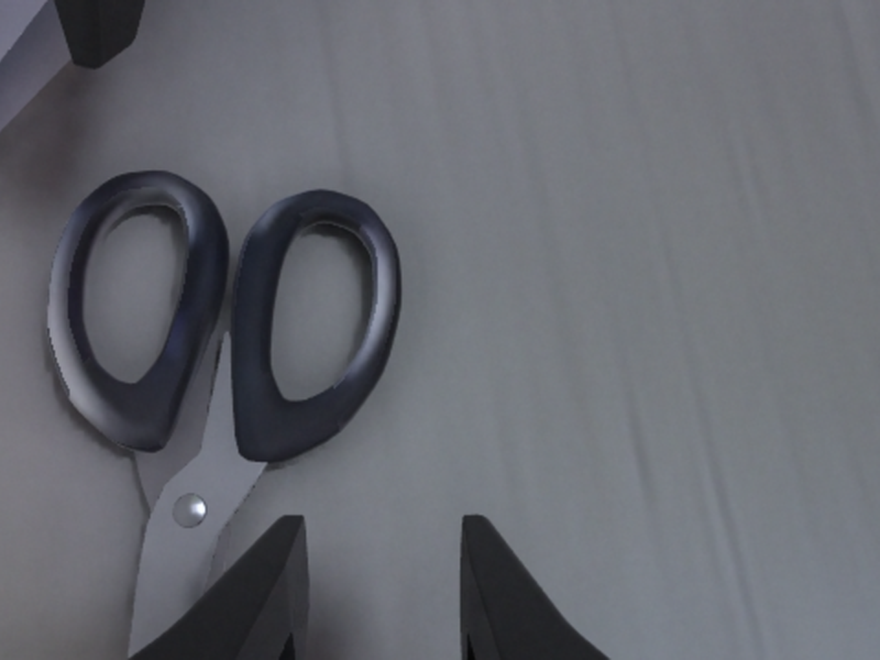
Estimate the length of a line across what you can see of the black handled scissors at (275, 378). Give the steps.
Actual size: about 5.4 cm
Edge pixels: (91, 424), (392, 349)
Size in the image = sqrt((392 - 91)^2 + (424 - 349)^2) = 310 px
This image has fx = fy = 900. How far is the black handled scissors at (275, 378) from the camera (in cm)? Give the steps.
Depth = focal length * actual size / size in the image = 900 * 5.4 / 310 = 15.7 cm
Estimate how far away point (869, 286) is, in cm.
17.7
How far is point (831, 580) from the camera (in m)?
0.163
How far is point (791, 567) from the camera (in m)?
0.164
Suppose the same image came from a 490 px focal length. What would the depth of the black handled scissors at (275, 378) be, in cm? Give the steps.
Depth = focal length * actual size / size in the image = 490 * 5.4 / 310 = 8.5 cm
